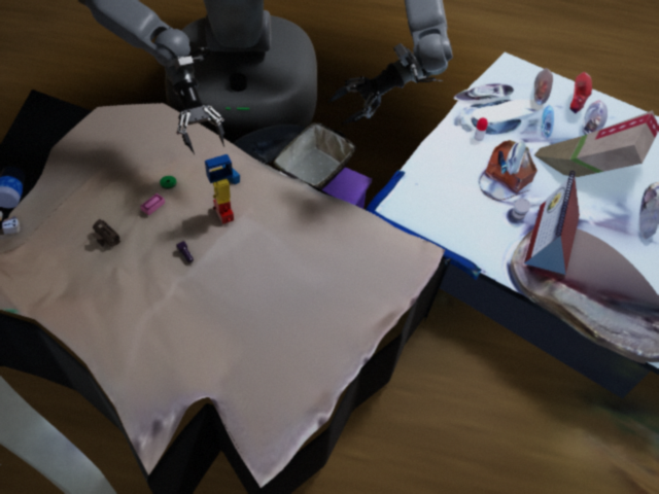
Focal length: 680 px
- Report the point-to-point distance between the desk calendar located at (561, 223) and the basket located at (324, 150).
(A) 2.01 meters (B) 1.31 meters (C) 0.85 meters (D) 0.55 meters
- C
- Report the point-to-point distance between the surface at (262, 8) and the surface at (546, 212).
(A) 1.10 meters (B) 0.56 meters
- A
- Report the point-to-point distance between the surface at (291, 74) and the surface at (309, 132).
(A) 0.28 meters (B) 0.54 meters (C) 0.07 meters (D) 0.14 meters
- A
